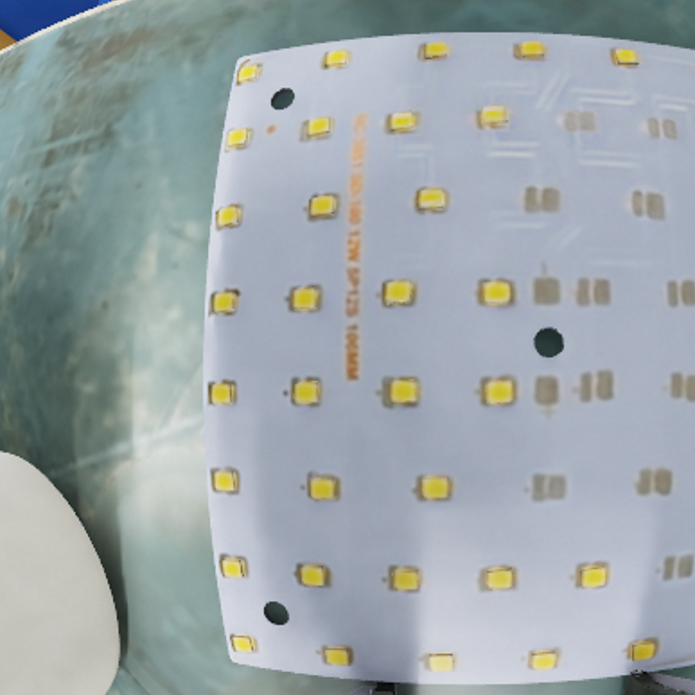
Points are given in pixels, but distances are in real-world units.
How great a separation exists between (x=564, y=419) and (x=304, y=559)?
0.04 meters

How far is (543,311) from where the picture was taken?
0.06 metres

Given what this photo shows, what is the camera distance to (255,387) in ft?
0.23

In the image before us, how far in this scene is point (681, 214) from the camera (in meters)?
0.06

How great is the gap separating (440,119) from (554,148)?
0.02 metres

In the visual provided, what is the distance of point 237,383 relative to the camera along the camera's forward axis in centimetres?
7.2

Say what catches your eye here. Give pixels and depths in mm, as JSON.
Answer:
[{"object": "white led circuit board", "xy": [464, 545], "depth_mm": 62}]

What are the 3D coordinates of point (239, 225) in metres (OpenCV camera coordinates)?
(-0.017, -0.018, 0.073)

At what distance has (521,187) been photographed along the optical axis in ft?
0.21

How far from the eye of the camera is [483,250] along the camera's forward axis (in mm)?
64

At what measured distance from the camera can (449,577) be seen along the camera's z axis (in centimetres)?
6.2

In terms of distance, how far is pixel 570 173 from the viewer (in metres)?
0.06

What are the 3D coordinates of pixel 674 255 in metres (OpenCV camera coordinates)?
(0.044, -0.013, 0.057)

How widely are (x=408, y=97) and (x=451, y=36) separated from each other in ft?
0.04

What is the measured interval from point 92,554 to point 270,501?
0.04 meters
